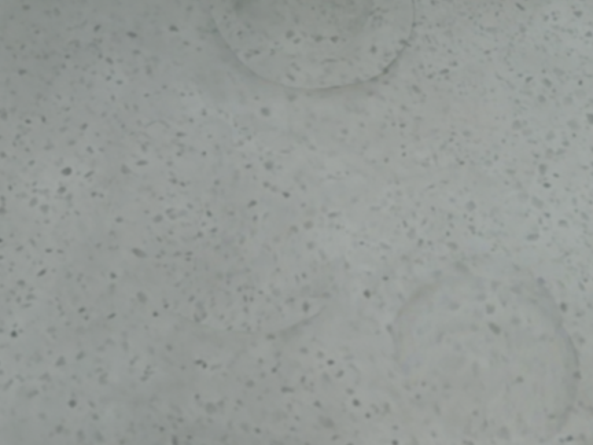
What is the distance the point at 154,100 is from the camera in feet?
1.077

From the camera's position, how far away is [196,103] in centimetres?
33.0

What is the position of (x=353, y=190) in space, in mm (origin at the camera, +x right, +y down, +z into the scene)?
(24, -13, 318)

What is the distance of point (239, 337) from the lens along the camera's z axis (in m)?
0.285

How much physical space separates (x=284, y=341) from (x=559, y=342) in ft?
0.361

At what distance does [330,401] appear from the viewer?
0.277 metres

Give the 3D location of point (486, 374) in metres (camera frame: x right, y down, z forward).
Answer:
(0.074, 0.061, 0.288)

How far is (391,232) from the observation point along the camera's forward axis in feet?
1.018

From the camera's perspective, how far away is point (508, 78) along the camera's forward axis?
34.8 cm

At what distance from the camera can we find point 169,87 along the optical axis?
332mm

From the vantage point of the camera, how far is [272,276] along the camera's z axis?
0.975 ft

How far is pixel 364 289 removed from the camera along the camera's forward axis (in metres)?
0.298

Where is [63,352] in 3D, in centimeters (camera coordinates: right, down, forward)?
(-9.4, 5.2, 27.6)

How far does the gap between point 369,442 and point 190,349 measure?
0.079 m
